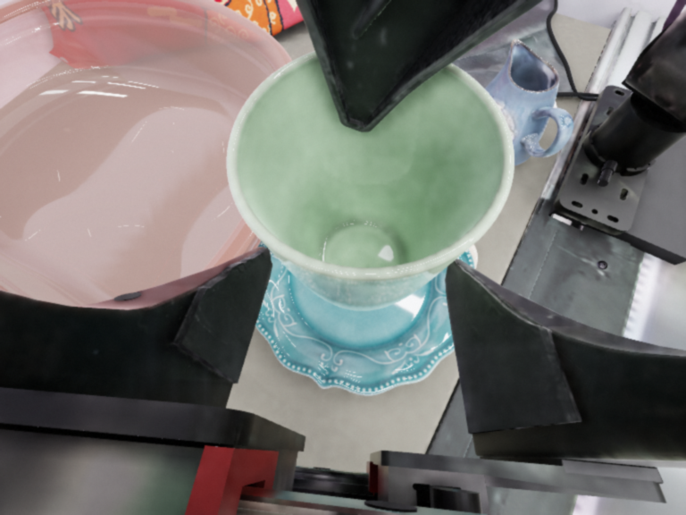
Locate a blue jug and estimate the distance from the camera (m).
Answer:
(518,93), 0.299 m

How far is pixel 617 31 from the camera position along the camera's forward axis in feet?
1.446

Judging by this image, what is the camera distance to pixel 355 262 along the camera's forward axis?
0.171 metres

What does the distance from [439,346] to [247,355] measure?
18.3 cm

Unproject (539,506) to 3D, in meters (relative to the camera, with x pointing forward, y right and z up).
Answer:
(0.241, 0.159, -0.201)

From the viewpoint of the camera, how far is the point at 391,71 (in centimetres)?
9.3

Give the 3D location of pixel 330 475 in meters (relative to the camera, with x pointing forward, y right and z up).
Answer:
(0.095, -0.004, -0.069)

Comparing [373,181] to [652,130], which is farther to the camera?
[652,130]

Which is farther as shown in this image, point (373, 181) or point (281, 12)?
point (281, 12)

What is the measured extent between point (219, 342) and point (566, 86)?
0.527 metres

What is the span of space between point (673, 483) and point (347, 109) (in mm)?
385

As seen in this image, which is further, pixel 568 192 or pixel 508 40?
pixel 508 40

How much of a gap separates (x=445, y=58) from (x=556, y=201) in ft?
1.039

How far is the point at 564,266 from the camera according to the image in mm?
314

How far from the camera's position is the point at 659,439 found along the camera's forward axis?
1.77 inches

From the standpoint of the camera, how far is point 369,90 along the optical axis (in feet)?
0.331

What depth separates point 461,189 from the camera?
4.20 inches

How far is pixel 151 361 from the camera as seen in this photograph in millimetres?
72
